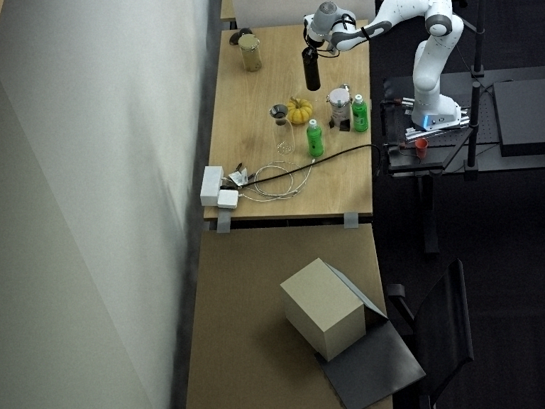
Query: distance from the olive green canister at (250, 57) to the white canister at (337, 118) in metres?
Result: 0.56
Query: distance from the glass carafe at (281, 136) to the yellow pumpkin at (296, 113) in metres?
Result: 0.22
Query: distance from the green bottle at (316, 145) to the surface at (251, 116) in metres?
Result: 0.42
